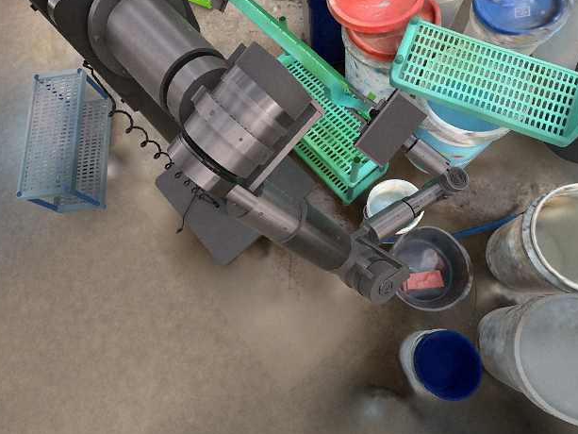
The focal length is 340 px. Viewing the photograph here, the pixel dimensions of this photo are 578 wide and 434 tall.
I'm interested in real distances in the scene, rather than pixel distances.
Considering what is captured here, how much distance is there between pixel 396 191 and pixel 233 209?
0.89 meters

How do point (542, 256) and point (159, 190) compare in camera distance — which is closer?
point (542, 256)

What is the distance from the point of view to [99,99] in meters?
1.52

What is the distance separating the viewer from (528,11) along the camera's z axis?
116.0 centimetres

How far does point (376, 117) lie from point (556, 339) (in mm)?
730

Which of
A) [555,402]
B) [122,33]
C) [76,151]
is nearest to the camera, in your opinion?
[122,33]

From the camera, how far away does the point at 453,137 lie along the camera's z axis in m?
1.03

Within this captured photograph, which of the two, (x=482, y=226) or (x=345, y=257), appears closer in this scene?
(x=345, y=257)

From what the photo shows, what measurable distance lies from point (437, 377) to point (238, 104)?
42.31 inches

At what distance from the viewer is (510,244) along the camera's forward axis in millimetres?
1041

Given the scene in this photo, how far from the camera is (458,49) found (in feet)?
3.35

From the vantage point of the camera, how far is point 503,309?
1.08 metres

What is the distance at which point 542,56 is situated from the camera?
137.0 cm

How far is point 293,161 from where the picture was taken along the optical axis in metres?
1.36

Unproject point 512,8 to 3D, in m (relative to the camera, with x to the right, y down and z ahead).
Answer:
(0.764, -0.710, 1.169)

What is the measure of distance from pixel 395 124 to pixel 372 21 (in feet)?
1.81

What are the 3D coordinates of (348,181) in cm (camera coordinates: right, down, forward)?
(19.3, -11.5, 110.4)
